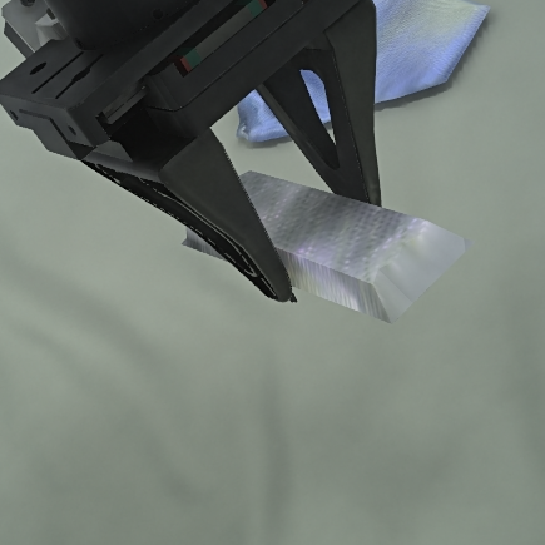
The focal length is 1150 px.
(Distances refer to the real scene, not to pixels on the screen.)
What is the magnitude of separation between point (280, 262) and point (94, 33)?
0.291 ft

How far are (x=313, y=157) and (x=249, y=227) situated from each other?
0.05 meters

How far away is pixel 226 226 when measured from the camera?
322 millimetres

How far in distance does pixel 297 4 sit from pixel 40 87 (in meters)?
0.07

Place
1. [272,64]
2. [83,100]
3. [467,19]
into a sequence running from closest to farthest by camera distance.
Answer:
[83,100]
[272,64]
[467,19]

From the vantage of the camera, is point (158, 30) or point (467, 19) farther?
point (467, 19)

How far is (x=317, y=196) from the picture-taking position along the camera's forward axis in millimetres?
370

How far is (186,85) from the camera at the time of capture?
0.966 ft

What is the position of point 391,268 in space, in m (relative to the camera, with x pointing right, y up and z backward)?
(0.033, 0.001, -0.323)

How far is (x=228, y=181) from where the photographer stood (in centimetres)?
31.5

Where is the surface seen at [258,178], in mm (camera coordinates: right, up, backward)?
(-5, 33, -399)

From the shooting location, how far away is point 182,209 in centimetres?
35.3

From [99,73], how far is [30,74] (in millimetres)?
42

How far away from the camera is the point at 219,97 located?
0.986ft

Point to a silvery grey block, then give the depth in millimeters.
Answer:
(394, 262), 323 millimeters

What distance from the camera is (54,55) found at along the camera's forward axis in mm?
325

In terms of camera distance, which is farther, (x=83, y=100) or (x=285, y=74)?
(x=285, y=74)

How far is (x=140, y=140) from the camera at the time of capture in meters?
0.32
